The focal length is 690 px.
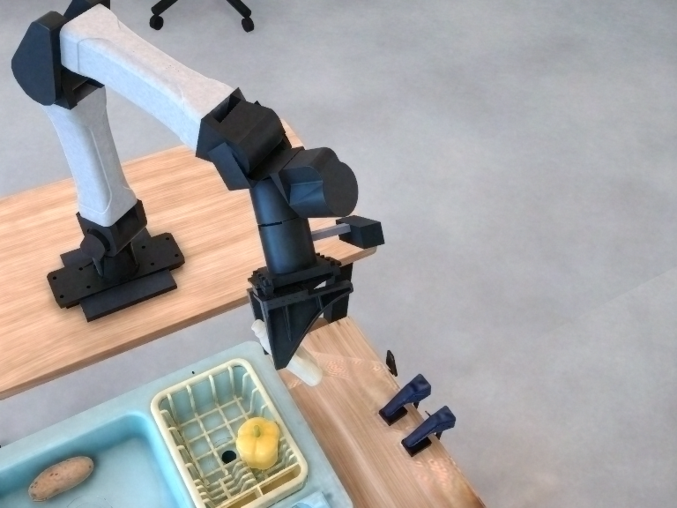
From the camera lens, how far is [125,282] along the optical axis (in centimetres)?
105.9

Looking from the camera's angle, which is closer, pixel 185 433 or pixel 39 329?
pixel 185 433

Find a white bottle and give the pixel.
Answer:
(301,358)

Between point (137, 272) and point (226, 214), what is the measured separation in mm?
193

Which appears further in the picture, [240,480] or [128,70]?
[240,480]

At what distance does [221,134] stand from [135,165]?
61.9 centimetres

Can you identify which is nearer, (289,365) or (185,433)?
(289,365)

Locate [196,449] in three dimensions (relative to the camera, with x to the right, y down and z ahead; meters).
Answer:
(-0.177, 0.242, 0.856)

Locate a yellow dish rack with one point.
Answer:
(264, 490)

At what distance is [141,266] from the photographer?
3.532 feet

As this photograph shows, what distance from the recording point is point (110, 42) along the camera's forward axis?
0.715 m

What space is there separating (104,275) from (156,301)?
3.39 inches

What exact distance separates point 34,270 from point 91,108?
1.217 ft

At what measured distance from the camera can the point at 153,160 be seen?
1.267 metres

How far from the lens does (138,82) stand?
0.714m

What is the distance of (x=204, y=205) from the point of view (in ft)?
3.934

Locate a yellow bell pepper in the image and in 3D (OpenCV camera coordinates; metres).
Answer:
[261, 436], at (-0.089, 0.209, 0.792)

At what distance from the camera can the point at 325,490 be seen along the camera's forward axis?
77.8 centimetres

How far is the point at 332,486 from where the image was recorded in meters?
0.782

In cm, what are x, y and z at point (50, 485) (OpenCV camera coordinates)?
(-32.9, 26.5, 79.0)

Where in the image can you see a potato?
(42, 489)

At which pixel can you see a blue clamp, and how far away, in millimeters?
(428, 426), 888 millimeters
